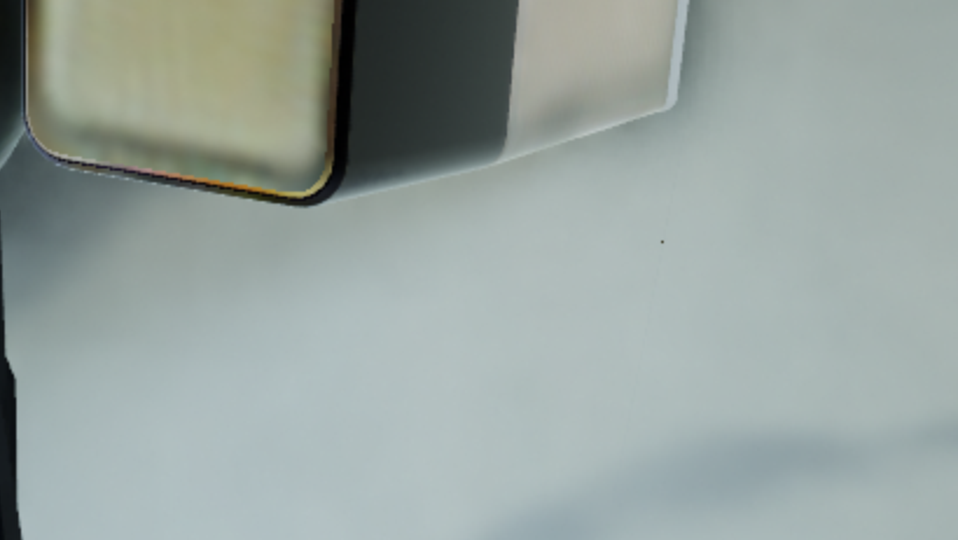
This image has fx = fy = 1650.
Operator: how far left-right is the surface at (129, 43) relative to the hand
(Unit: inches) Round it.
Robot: 2 inches left
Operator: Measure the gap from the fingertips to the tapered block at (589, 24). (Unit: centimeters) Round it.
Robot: 13 centimeters
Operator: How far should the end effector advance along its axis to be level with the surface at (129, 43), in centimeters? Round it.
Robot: 6 centimeters
